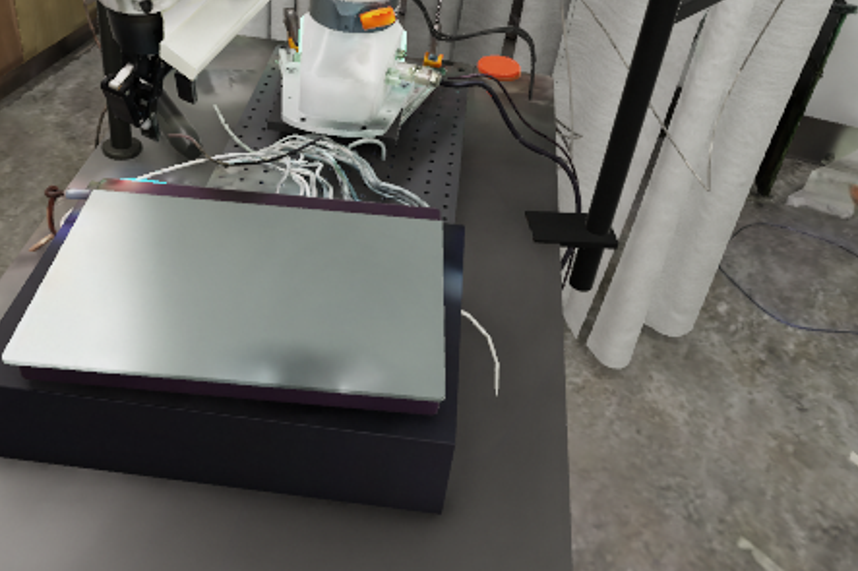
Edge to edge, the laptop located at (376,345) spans 0.338 m.
